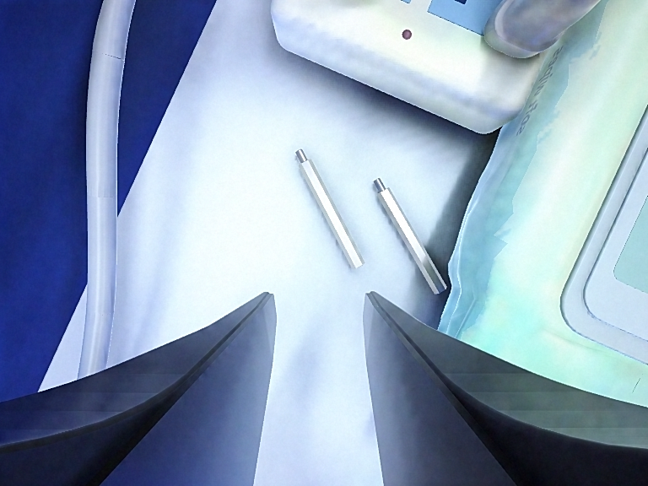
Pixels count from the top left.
Does the end effector have to travel left to line up with the point at (531, 22)? Reply YES or NO. -> NO
How far to the side of the end effector does the metal spacer at (328, 210) lie? Use a full sentence. -> The lateral offset of the metal spacer at (328, 210) from the gripper fingertips is 0.003 meters right.
how much distance between gripper fingers and the point at (180, 167)
Use a full sentence. -> The gap from the gripper tips to the point at (180, 167) is around 0.088 meters.
Which side would I find the point at (283, 204) on relative to my fingers, left or right? Use a full sentence. -> To line up with the point at (283, 204), the gripper must shift left.
The metal spacer at (328, 210): how far in front of the fingers, along the direction the hand points? Use a full sentence. -> Only counting the approach direction, the metal spacer at (328, 210) is forward of the fingertip plane by 0.054 meters.
